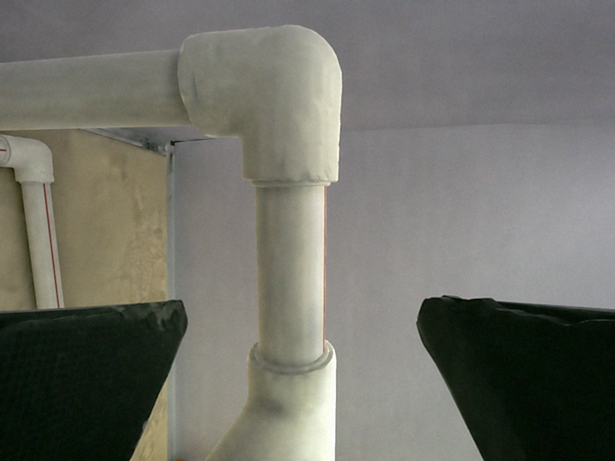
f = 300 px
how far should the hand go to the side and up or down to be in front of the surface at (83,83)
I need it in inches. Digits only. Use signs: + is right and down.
[-3.1, -2.3]
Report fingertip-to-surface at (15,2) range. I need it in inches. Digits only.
12.7
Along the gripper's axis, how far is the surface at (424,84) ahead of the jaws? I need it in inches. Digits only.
12.9
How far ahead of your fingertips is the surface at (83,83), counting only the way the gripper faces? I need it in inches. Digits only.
1.6
